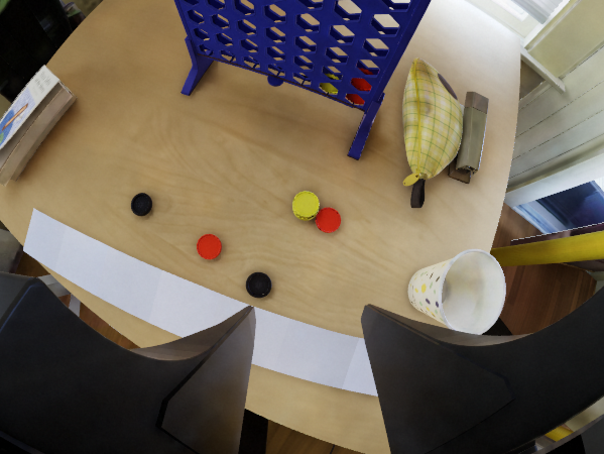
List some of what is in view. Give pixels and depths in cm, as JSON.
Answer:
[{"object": "stapler", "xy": [471, 116], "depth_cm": 35.3}, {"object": "white patterned paper cup", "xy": [472, 291], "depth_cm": 31.0}, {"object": "white paper strip", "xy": [172, 305], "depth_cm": 34.0}]

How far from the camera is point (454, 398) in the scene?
52mm

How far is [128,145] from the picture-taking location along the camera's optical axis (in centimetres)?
36.8

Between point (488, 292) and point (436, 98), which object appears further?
point (436, 98)

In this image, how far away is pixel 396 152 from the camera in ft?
1.284

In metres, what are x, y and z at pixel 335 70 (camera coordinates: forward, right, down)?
(0.406, 0.053, -0.240)

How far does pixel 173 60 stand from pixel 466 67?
1.693ft

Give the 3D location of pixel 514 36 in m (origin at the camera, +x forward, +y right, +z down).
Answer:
(0.468, 0.514, -0.446)

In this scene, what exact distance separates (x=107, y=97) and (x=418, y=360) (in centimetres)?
52.9

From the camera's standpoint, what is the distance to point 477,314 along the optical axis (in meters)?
0.283

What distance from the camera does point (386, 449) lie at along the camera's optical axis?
0.328 meters

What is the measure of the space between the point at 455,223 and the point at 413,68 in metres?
0.240

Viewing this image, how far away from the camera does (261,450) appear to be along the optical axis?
18.83 inches

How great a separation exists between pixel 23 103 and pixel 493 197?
0.794m

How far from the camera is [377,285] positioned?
1.190 feet

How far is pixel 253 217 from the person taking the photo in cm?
36.5

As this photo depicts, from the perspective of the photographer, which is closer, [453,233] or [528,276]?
[453,233]

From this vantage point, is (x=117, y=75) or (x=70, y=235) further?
(x=117, y=75)
